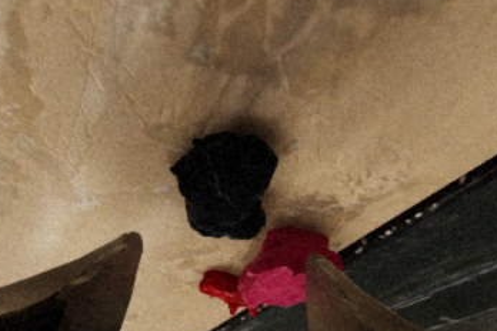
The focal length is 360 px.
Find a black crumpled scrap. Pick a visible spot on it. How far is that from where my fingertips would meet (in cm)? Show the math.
Where the fingertips would meet: pixel (223, 239), depth ≈ 14.1 cm
Black crumpled scrap: pixel (210, 183), depth ≈ 14.7 cm
Forward = object depth − fingertip depth = 14.7 − 14.1 = 0.6 cm
Right of the fingertips ≈ -0.5 cm
Down from the fingertips ≈ -2.2 cm
Distance = √(forward² + right² + down²) = √(0.6² + (-0.5)² + (-2.2)²) = 2.3 cm
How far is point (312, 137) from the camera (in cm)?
14.7
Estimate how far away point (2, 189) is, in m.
0.192
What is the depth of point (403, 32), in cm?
11.2
